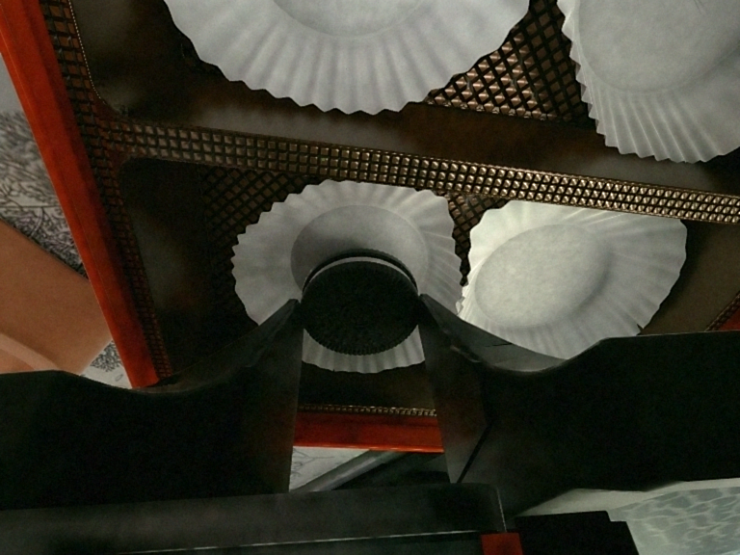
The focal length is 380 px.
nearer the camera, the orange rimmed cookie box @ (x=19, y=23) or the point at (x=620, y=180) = the orange rimmed cookie box @ (x=19, y=23)
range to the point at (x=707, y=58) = 0.122 meters
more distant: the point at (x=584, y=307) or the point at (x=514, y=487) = the point at (x=584, y=307)
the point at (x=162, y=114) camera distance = 0.088 meters
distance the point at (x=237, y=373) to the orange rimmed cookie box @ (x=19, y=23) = 0.075 meters
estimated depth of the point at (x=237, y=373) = 0.081 meters
